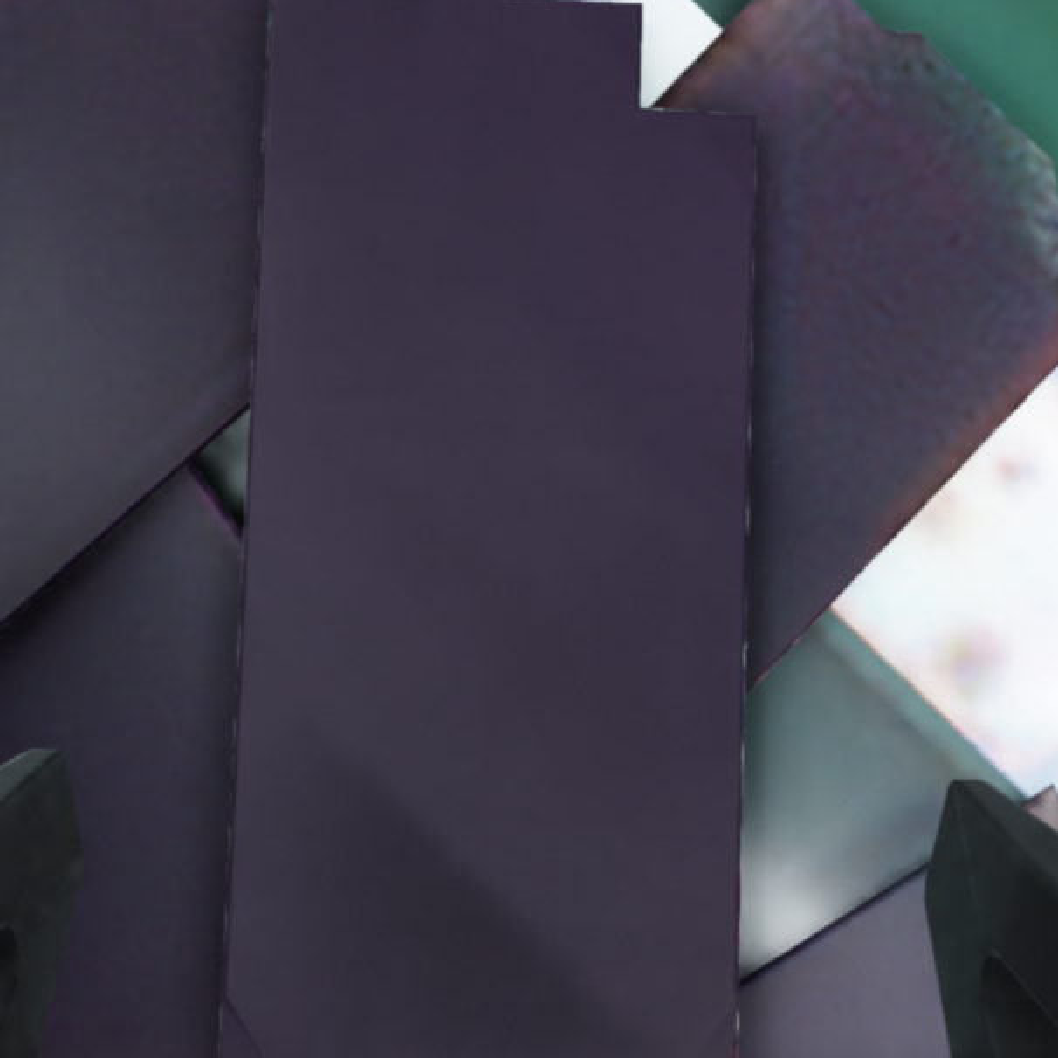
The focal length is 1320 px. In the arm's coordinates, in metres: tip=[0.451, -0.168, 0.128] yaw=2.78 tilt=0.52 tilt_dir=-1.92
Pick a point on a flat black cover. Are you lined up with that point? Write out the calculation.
Flat black cover: at (557, 226)
Spot straight below the gripper: (516, 729)
Offset right in the picture ~ 0.003 m
Offset up in the picture ~ 0.064 m
Picture right, in the arm's axes = (cos(yaw), sin(yaw)) = (cos(2.78), sin(2.78)) = (-0.935, 0.354)
Picture up, in the arm's axes = (-sin(yaw), cos(yaw)) = (-0.354, -0.935)
Move = offset right * picture right + offset up * picture up = 0.003 * (-0.935, 0.354) + 0.064 * (-0.354, -0.935) = (-0.025, -0.059) m
New position = tip + move = (0.451, -0.168) + (-0.025, -0.059) = (0.426, -0.227) m
Length of the move = sqrt((-0.025)**2 + (-0.059)**2) = 0.064 m
Lined up (within 0.02 m)? 0.064 >= 0.02, so no
